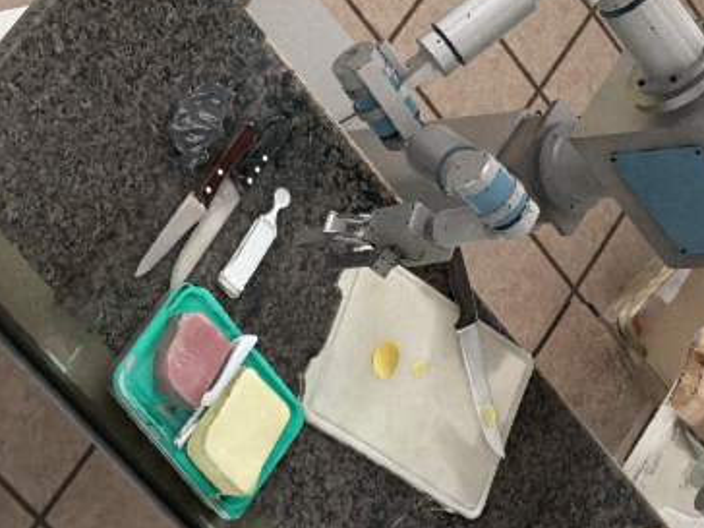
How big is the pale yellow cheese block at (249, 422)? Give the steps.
Real size ≈ 14.6 cm
Endpoints: (209, 479), (272, 391)
Size in pixels = sqrt((272 - 209)^2 + (479 - 391)^2) = 108 px
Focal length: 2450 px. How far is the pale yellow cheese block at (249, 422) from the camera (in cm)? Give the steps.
Distance = focal length * real size / size in pixels = 2450 * 14.6 / 108 = 331.2 cm
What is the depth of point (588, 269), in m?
4.985
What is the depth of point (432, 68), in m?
3.186
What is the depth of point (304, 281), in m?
3.328
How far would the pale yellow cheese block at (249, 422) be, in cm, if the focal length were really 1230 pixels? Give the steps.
Distance = focal length * real size / size in pixels = 1230 * 14.6 / 108 = 166.3 cm
